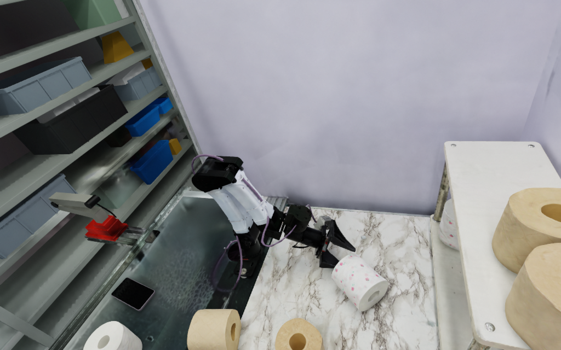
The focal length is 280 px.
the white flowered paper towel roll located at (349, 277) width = 4.2 inches.
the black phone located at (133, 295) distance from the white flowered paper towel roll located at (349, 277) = 29.4 inches.
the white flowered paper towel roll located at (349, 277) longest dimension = 6.0 inches.
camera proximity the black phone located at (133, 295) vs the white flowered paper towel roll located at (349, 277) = The white flowered paper towel roll.
